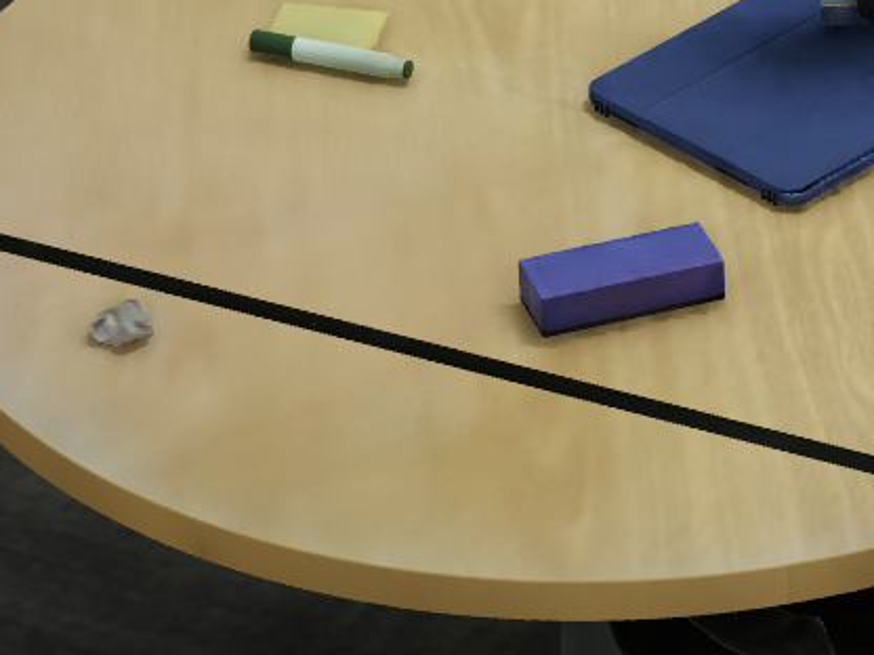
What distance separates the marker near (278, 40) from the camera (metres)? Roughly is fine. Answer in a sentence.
The camera is separated from the marker near (278, 40) by 3.9 m.
